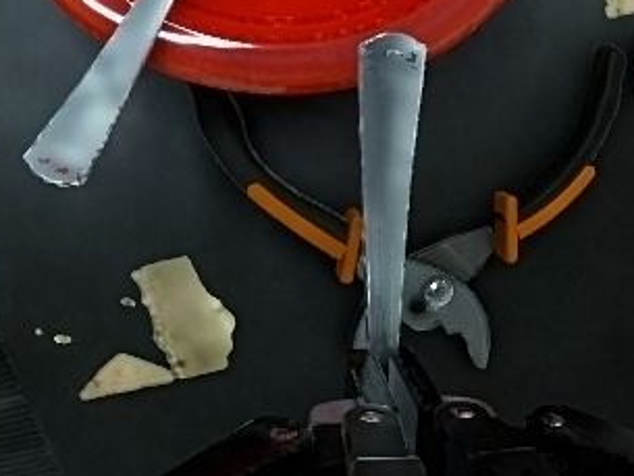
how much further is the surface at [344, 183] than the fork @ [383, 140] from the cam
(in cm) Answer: 8.0 centimetres
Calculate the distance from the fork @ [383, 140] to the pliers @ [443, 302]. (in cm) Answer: 9.7 centimetres
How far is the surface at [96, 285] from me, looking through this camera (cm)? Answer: 23.3 centimetres
